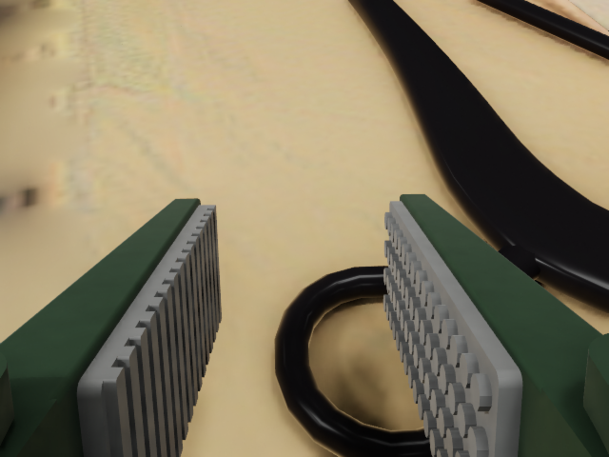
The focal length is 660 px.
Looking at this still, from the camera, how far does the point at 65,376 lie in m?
0.05

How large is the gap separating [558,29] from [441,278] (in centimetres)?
20.0

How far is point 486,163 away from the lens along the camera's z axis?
183mm

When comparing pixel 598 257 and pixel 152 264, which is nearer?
pixel 152 264

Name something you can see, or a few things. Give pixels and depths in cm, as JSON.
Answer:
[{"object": "black plastic hanger", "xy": [519, 182], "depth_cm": 17.7}]

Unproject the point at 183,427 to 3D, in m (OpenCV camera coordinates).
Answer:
(-0.015, 0.025, 0.083)

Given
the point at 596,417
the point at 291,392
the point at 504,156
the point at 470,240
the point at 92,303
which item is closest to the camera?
the point at 596,417

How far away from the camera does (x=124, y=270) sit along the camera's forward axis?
0.255ft

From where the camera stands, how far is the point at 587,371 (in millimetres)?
44

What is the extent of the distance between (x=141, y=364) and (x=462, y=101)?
0.17 meters

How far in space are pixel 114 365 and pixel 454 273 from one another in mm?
40

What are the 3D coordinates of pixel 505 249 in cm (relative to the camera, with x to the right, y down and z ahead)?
(4.9, 0.5, 16.1)

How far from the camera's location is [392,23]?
0.793 feet

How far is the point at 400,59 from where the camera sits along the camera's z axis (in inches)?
8.82

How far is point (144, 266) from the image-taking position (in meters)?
0.08

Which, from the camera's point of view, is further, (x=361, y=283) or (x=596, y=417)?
(x=361, y=283)

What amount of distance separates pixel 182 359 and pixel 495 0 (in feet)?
0.74

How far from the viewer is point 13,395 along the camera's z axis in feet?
0.16
